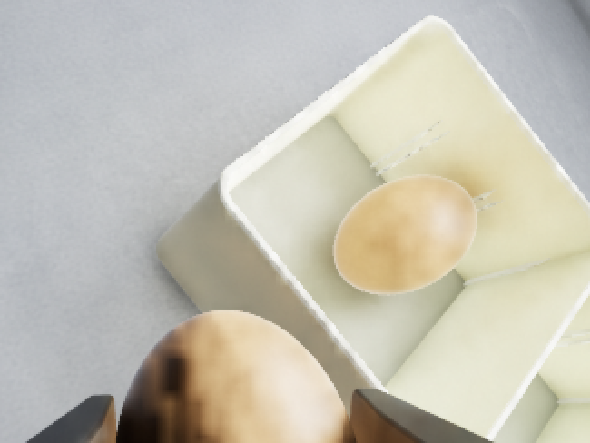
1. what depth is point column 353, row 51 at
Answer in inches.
It's about 11.9 inches away.
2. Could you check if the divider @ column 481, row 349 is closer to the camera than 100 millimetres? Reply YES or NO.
NO
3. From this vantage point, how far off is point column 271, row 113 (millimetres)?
Its depth is about 265 millimetres.
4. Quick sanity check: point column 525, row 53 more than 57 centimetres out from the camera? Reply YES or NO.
NO
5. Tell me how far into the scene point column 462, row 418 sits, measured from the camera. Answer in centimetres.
About 19.5 centimetres from the camera.
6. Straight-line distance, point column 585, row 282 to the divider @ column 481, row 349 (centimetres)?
They're about 4.0 centimetres apart.
